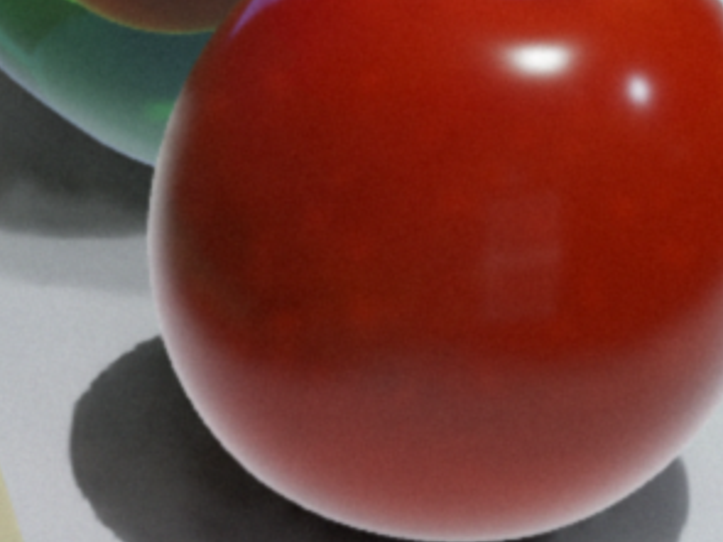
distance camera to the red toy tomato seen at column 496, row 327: 15 inches
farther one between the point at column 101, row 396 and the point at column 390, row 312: the point at column 101, row 396
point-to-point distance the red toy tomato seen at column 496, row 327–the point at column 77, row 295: 4 inches
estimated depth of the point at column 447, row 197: 15 inches
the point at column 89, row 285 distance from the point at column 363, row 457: 3 inches
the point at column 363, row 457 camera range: 15 inches
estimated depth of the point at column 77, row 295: 18 inches
